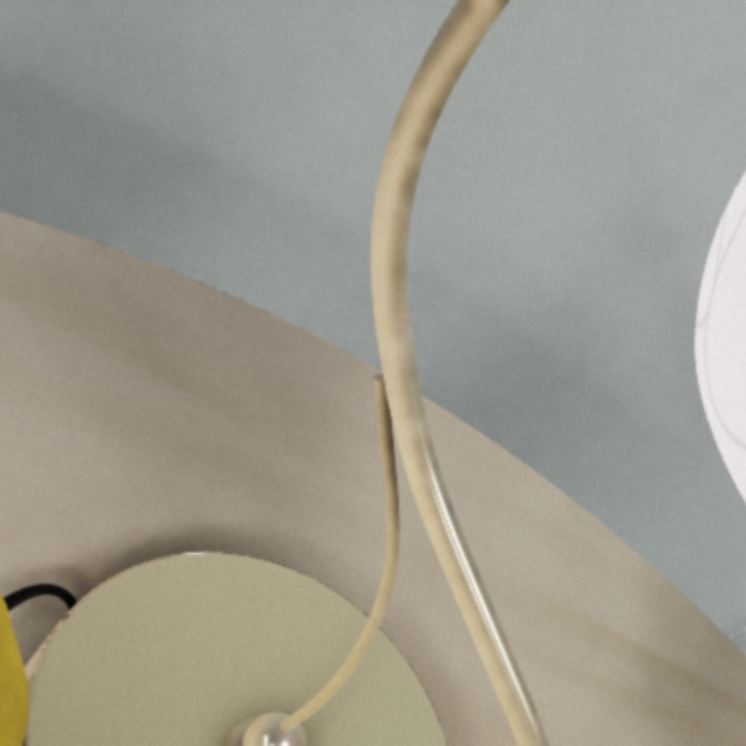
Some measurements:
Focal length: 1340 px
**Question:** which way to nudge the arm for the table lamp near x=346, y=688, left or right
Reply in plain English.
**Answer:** To bring the tool in line with the table lamp near x=346, y=688, nudge it left.

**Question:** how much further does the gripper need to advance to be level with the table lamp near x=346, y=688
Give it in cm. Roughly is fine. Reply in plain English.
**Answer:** Along the tool axis, the table lamp near x=346, y=688 sits beyond the tool tip by 25 cm.

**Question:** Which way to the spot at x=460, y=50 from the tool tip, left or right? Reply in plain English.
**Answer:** Compared with the jaws, the spot at x=460, y=50 is off to the left.

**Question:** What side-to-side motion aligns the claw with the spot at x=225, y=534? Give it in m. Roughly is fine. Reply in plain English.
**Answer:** The left/right gap between the gripper fingers and the spot at x=225, y=534 measures 0.11 m left.

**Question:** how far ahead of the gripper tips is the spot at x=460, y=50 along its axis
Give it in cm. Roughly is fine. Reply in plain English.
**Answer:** The remaining forward travel before the fingers are even with the spot at x=460, y=50 is 19 cm.

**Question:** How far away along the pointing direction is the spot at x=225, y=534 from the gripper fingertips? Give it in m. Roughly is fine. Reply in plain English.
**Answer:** Measured along the approach axis, the fingertips are short of the spot at x=225, y=534 by 0.31 m.

